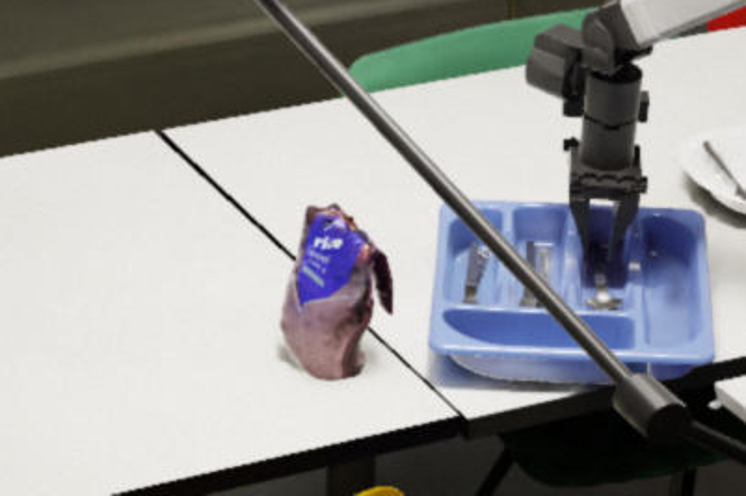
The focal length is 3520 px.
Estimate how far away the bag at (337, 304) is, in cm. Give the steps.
Physical size ≈ 15.6 cm
Edge pixels: (318, 378), (358, 226)
Apparent size = sqrt((358 - 318)^2 + (378 - 226)^2) = 157 px
Depth = focal length * physical size / apparent size = 3520 * 15.6 / 157 = 349.8 cm
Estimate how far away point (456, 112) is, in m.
4.119
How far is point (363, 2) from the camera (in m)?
5.312
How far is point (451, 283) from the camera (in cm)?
369.8
